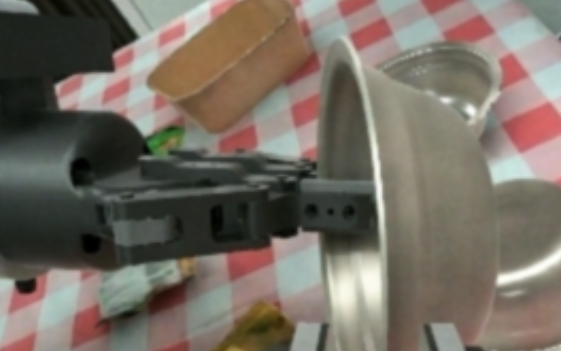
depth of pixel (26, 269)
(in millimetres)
Roughly 321 mm

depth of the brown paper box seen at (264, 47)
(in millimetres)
Roughly 658 mm

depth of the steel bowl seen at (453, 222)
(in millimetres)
Roughly 171 mm

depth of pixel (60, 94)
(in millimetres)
Roughly 952 mm

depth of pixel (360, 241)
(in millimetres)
Roughly 273 mm

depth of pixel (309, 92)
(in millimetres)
Roughly 652 mm

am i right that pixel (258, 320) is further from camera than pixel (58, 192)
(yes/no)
Yes

